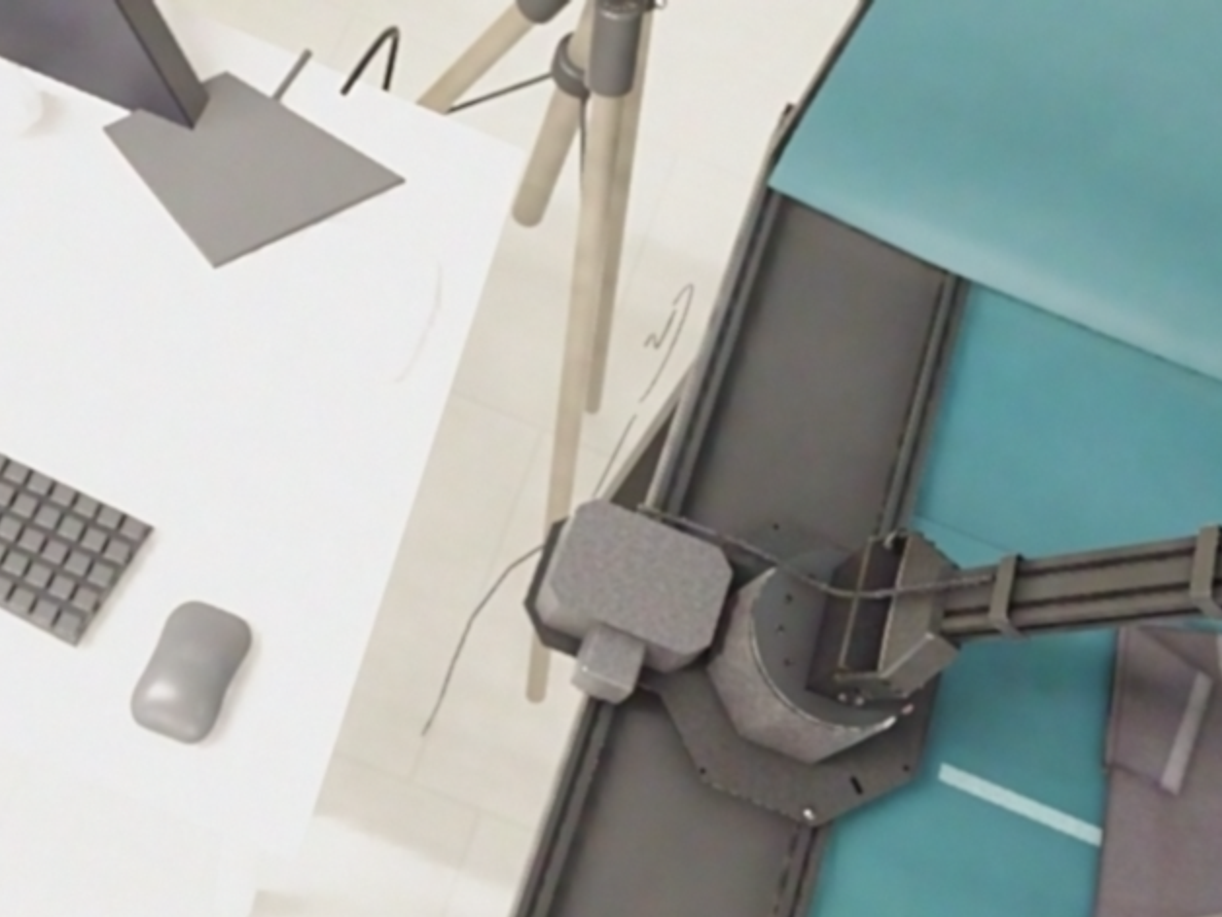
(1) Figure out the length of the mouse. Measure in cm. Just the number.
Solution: 9.6
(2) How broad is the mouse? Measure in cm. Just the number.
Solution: 5.6
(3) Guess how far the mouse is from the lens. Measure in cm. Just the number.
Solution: 94.8
